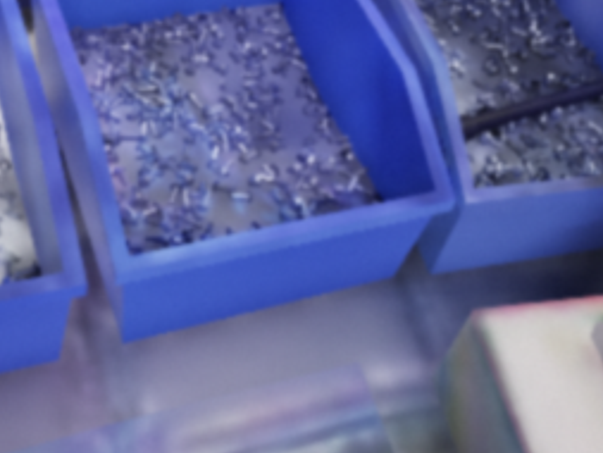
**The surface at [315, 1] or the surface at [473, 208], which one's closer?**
The surface at [473, 208]

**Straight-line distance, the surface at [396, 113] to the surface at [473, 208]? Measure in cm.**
4.1 centimetres

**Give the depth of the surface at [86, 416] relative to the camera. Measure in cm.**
27.5 centimetres

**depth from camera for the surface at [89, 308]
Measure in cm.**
29.7 centimetres

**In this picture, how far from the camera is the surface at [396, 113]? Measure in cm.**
30.3 centimetres

